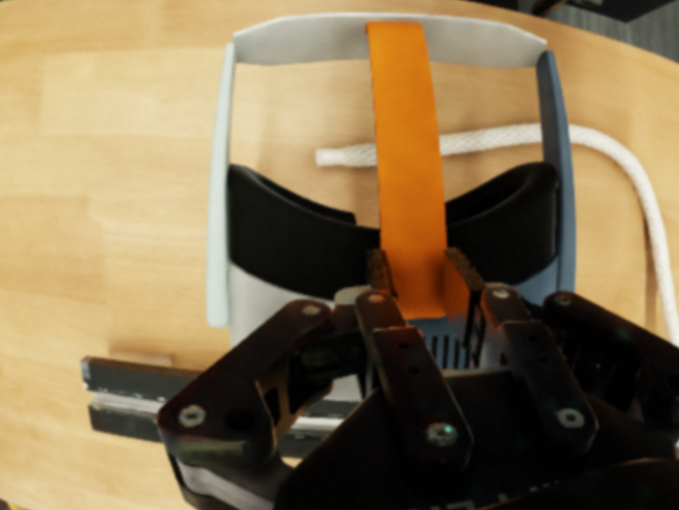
| the white rope located at (618, 154) offset from the fingertips along pointing direction (cm) | 18.6 |
| end effector aim correction toward the white rope located at (618, 154) (cm) | right by 22.6 / up by 2.6 |
